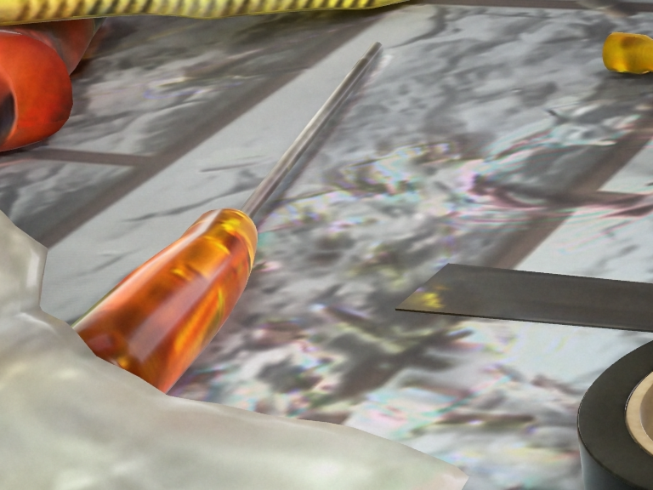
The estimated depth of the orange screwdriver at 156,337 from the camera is 39.2 centimeters.
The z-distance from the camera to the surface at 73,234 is 47.5 centimeters.
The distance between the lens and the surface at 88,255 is 46.4 centimeters.
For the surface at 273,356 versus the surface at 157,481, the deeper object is the surface at 273,356.
